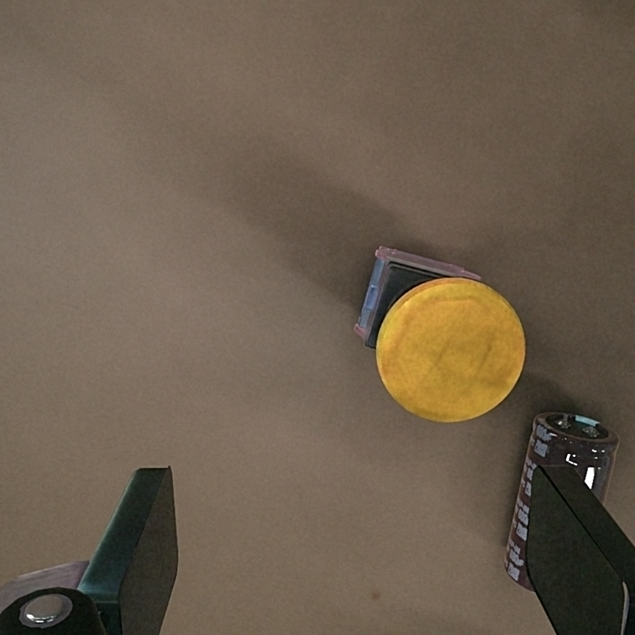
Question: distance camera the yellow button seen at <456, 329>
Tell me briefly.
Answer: That's 18.1 cm.

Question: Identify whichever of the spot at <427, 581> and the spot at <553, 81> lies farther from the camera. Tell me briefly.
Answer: My answer is the spot at <427, 581>.

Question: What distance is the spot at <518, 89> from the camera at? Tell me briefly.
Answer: Maybe 24.4 cm.

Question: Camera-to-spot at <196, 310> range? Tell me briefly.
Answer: The depth is 26.1 cm.

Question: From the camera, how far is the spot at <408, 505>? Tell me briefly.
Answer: Its depth is about 28.0 cm.

